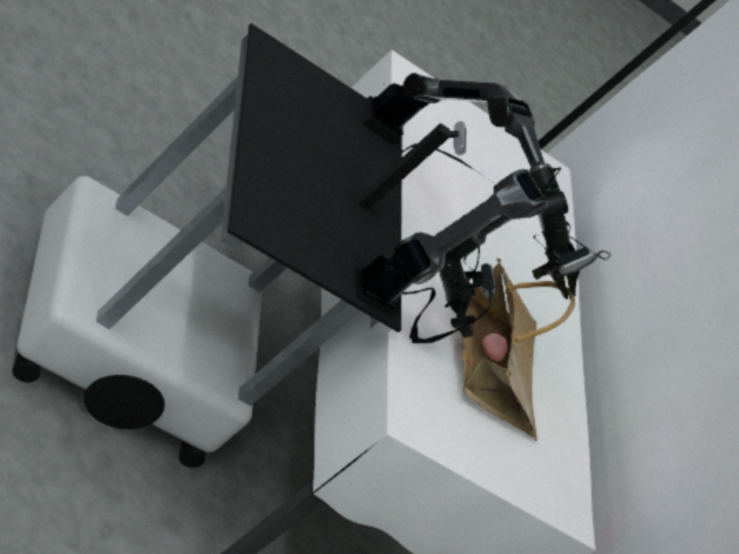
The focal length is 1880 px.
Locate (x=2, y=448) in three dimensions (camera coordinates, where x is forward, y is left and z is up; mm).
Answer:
(4373, 856, -400)

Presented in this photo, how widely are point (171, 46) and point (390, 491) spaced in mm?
2064

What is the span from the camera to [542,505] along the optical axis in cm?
434.5

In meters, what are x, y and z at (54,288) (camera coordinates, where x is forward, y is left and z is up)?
(4.457, 0.748, -0.028)

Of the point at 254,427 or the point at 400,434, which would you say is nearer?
the point at 400,434

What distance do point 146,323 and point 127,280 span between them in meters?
0.124

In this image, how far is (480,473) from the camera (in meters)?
4.255

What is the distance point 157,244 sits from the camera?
4.768 meters

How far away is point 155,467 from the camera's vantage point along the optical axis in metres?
4.672

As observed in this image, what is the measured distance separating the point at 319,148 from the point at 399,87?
0.300m

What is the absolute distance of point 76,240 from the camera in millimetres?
4572

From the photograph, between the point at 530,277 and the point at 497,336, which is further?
the point at 530,277

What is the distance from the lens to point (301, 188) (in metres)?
4.293

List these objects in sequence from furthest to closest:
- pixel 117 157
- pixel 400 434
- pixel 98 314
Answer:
pixel 117 157
pixel 98 314
pixel 400 434

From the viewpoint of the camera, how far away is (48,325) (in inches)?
173.46

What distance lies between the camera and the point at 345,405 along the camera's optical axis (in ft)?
14.178

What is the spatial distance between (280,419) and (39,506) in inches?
36.50
